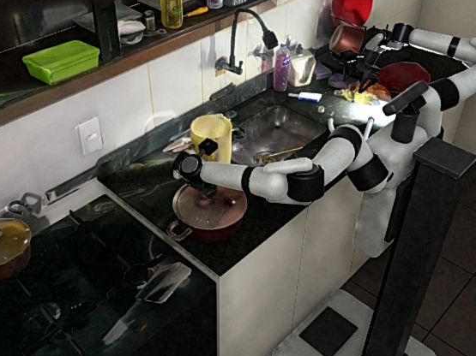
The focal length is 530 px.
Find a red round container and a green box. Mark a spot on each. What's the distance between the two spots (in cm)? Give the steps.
Red round container: at (351, 10), depth ≈ 227.8 cm
Green box: at (88, 66), depth ≈ 161.2 cm
Offset across the image ≈ 103.7 cm
Depth offset = 227.8 − 161.2 = 66.6 cm
Distance = √(offset across the image² + depth offset²) = √(103.7² + 66.6²) = 123.2 cm
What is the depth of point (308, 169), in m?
1.204
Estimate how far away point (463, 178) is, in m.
1.404
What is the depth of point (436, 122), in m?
1.516
